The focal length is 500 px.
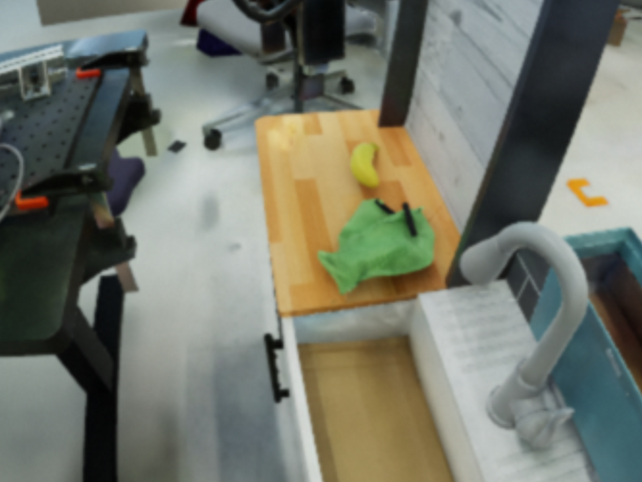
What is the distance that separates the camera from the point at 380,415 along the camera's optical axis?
0.563 meters

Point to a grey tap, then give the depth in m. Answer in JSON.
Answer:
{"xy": [477, 270], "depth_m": 0.410}

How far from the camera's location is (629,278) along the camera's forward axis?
40.8cm

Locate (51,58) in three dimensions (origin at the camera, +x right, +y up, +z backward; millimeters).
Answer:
(-380, 243, -592)

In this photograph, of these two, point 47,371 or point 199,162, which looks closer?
point 47,371

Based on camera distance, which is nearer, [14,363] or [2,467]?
[2,467]

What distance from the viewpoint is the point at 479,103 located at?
1.795 ft

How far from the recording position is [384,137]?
2.577ft

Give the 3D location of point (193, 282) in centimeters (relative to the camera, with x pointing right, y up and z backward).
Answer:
(-34.0, -11.1, -130.1)

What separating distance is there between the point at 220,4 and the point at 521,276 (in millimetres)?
1557

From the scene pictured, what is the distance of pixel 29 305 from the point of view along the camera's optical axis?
38.3cm

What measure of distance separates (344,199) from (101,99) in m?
0.361

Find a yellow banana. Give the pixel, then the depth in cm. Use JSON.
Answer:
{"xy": [365, 172], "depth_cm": 68.3}

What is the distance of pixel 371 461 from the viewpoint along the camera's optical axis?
51.7 centimetres

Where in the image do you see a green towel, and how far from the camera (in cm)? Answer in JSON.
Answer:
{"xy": [405, 245], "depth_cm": 58.7}

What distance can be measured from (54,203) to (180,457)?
2.339 ft

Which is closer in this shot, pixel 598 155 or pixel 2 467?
pixel 2 467

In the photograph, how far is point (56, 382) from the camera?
3.522ft

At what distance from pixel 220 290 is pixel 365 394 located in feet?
2.539

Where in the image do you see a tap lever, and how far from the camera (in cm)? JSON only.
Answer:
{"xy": [540, 434], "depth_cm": 38.8}

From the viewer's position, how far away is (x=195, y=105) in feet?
6.260
